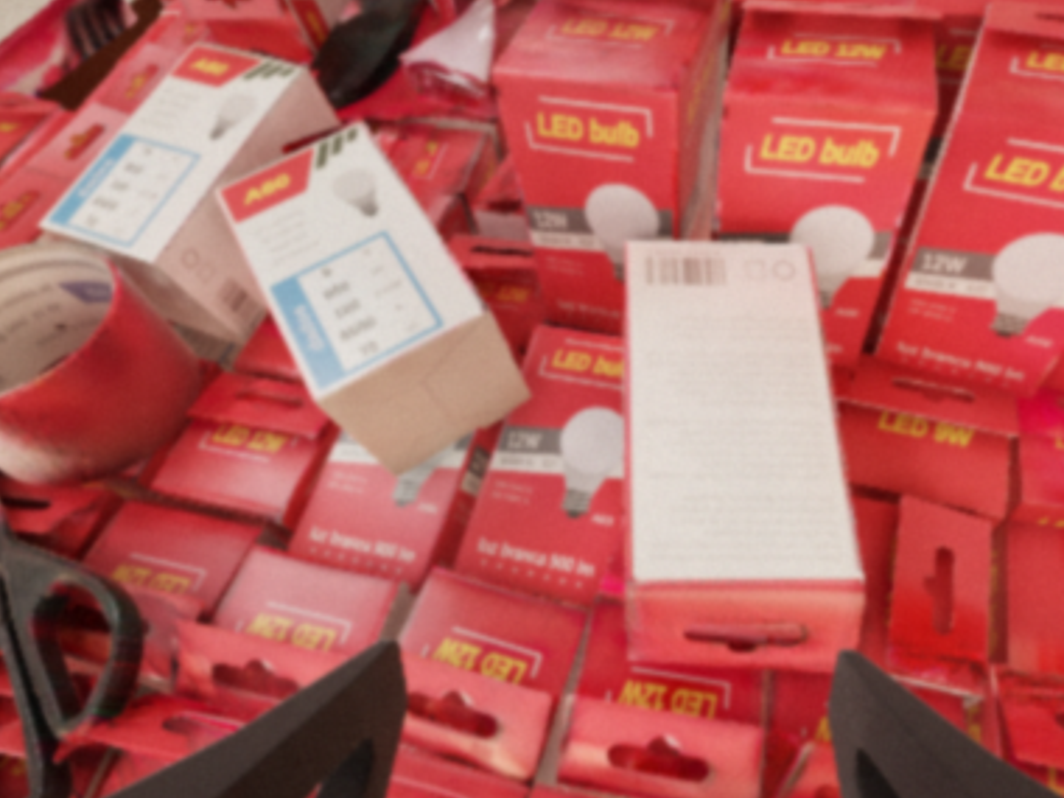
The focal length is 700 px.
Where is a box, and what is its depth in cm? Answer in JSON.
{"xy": [763, 541], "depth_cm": 16.9}
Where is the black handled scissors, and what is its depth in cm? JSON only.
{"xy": [18, 606], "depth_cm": 22.0}
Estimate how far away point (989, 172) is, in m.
0.20
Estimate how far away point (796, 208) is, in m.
0.22
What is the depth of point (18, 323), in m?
0.28
